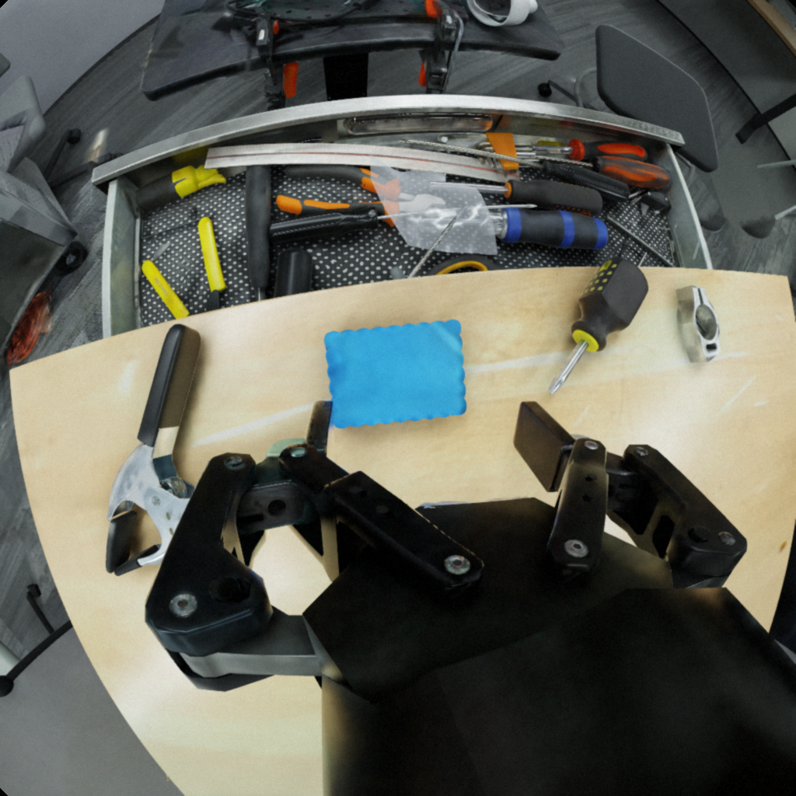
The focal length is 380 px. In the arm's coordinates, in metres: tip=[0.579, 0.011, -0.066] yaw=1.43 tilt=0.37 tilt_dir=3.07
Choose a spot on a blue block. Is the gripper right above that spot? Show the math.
Blue block: pixel (428, 355)
Spot straight below the gripper: (420, 412)
Offset right in the picture ≈ 0.003 m
Offset up in the picture ≈ 0.026 m
Picture right, in the arm's axes = (cos(yaw), sin(yaw)) = (cos(1.43), sin(1.43)) = (0.140, 0.990)
Picture up, in the arm's axes = (-sin(yaw), cos(yaw)) = (-0.990, 0.140)
Move = offset right × picture right + offset up × picture up = 0.003 × (0.140, 0.990) + 0.026 × (-0.990, 0.140) = (-0.025, 0.007) m
Goal = tip + move = (0.579, 0.011) + (-0.025, 0.007) = (0.554, 0.018) m
Length of the move = √((-0.025)² + 0.007²) = 0.026 m
Lined up (within 0.02 m)? 0.026 ≥ 0.02, so no
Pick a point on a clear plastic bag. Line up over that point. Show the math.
Clear plastic bag: pixel (440, 204)
Spot straight below the gripper: (420, 412)
Offset right in the picture ≈ 0.037 m
Offset up in the picture ≈ 0.169 m
Picture right, in the arm's axes = (cos(yaw), sin(yaw)) = (cos(1.43), sin(1.43)) = (0.140, 0.990)
Picture up, in the arm's axes = (-sin(yaw), cos(yaw)) = (-0.990, 0.140)
Move = offset right × picture right + offset up × picture up = 0.037 × (0.140, 0.990) + 0.169 × (-0.990, 0.140) = (-0.162, 0.060) m
Goal = tip + move = (0.579, 0.011) + (-0.162, 0.060) = (0.417, 0.071) m
Length of the move = √((-0.162)² + 0.060²) = 0.173 m
Lined up before the move (within 0.02 m)? 0.173 ≥ 0.02, so no
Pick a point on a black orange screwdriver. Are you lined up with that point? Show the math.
Black orange screwdriver: pixel (583, 199)
Spot straight below the gripper: (420, 412)
Offset right in the picture ≈ 0.181 m
Offset up in the picture ≈ 0.197 m
Picture right, in the arm's axes = (cos(yaw), sin(yaw)) = (cos(1.43), sin(1.43)) = (0.140, 0.990)
Picture up, in the arm's axes = (-sin(yaw), cos(yaw)) = (-0.990, 0.140)
Move = offset right × picture right + offset up × picture up = 0.181 × (0.140, 0.990) + 0.197 × (-0.990, 0.140) = (-0.170, 0.207) m
Goal = tip + move = (0.579, 0.011) + (-0.170, 0.207) = (0.409, 0.218) m
Length of the move = √((-0.170)² + 0.207²) = 0.268 m
Lined up (within 0.02 m)? 0.268 ≥ 0.02, so no
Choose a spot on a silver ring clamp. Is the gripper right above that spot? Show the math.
Silver ring clamp: pixel (689, 307)
Spot straight below the gripper: (420, 412)
Offset right in the picture ≈ 0.195 m
Offset up in the picture ≈ 0.070 m
Picture right, in the arm's axes = (cos(yaw), sin(yaw)) = (cos(1.43), sin(1.43)) = (0.140, 0.990)
Picture up, in the arm's axes = (-sin(yaw), cos(yaw)) = (-0.990, 0.140)
Move = offset right × picture right + offset up × picture up = 0.195 × (0.140, 0.990) + 0.070 × (-0.990, 0.140) = (-0.042, 0.203) m
Goal = tip + move = (0.579, 0.011) + (-0.042, 0.203) = (0.537, 0.214) m
Length of the move = √((-0.042)² + 0.203²) = 0.207 m
Lined up (within 0.02 m)? 0.207 ≥ 0.02, so no
